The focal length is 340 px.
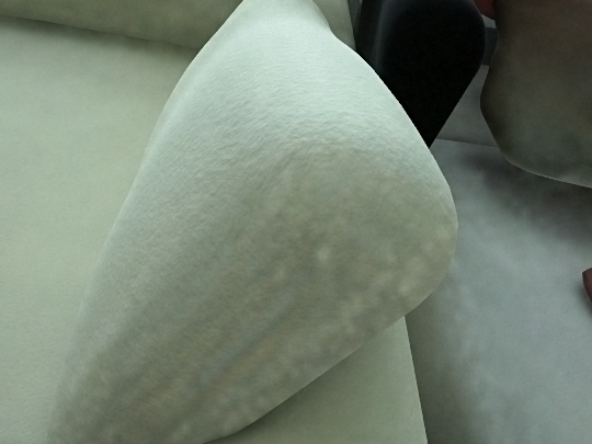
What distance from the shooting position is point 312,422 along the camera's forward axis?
0.16 meters

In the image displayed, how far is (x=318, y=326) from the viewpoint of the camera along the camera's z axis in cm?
11.0

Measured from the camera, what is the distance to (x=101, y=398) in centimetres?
15.1

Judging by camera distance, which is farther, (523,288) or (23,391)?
(523,288)

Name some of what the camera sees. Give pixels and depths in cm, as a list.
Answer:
- sofa arm cushion (326, 243): 9.6 cm
- patterned cushion (562, 103): 41.3 cm

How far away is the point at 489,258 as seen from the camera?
1.273ft

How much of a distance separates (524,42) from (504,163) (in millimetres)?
166

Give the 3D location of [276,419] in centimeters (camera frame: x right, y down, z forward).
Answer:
(-0.9, 10.0, 16.3)

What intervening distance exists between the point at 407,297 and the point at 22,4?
83.2 centimetres

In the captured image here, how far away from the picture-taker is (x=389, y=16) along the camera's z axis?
1.171 ft

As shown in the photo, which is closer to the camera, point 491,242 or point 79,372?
point 79,372

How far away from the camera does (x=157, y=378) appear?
13.1 cm

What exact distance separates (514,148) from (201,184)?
0.42 metres

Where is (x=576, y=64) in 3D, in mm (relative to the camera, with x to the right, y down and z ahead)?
(350, -190, 433)

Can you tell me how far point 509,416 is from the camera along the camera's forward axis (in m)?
0.27

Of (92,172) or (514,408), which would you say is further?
(92,172)

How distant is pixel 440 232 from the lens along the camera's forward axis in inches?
4.20

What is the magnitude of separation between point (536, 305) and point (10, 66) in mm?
772
